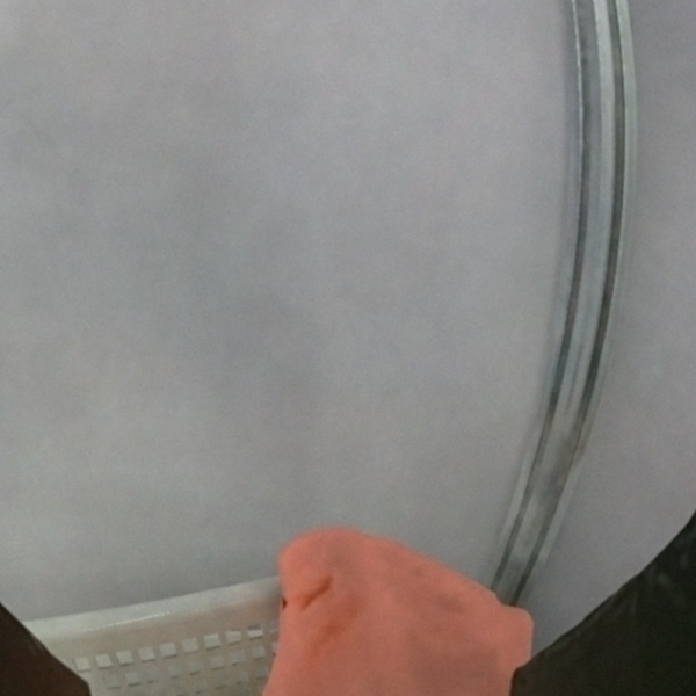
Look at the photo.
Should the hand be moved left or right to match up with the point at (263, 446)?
left
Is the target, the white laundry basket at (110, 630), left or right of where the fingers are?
left
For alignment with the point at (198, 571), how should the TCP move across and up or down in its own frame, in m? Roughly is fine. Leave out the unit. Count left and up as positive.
+0.06, -0.03
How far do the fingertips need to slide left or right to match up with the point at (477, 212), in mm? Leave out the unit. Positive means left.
-104
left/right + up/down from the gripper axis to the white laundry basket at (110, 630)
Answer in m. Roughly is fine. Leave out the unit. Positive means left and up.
+0.08, -0.03
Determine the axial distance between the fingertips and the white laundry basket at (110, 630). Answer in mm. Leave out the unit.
107
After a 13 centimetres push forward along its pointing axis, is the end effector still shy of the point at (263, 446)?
Yes
